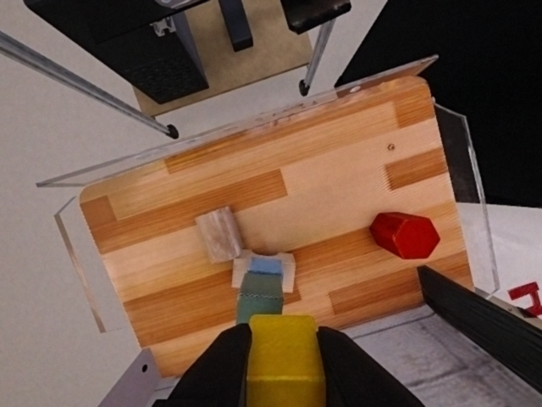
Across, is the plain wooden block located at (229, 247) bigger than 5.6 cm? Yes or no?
no
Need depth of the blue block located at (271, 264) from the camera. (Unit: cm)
approximately 16.1 cm
